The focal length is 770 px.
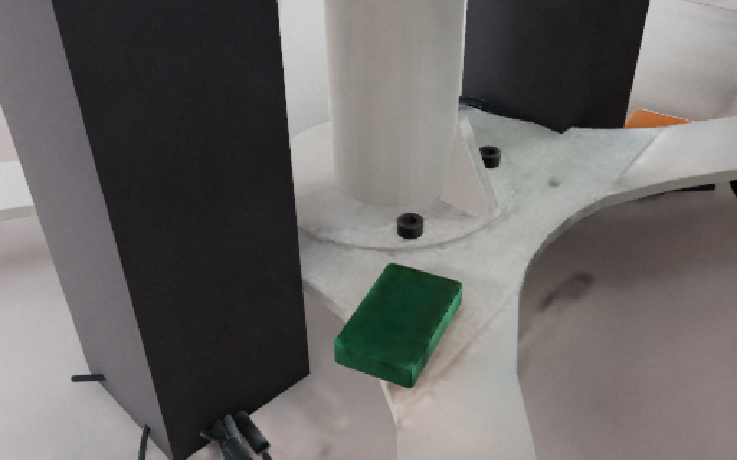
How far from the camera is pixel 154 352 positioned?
1.784ft

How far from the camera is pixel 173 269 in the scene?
522mm

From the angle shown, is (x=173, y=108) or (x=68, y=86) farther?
(x=173, y=108)

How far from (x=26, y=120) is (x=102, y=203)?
0.309ft

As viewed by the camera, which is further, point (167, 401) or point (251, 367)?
point (251, 367)

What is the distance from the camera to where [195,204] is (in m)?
0.511

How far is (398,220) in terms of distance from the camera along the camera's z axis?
680 millimetres

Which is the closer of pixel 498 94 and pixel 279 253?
pixel 279 253

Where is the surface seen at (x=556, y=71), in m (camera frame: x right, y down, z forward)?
(0.194, -0.164, 0.798)

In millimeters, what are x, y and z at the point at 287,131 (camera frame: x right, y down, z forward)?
(-57, -69, 542)

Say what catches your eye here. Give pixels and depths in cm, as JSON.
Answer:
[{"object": "green rectangular block", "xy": [431, 301], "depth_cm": 58.5}]

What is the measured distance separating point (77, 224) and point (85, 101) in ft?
0.420

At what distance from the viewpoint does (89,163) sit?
0.451 m

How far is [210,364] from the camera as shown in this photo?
0.591m

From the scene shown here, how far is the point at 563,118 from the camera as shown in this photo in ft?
2.683

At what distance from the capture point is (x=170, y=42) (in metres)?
0.446

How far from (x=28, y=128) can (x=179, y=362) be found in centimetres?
19.3

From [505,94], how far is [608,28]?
127 mm
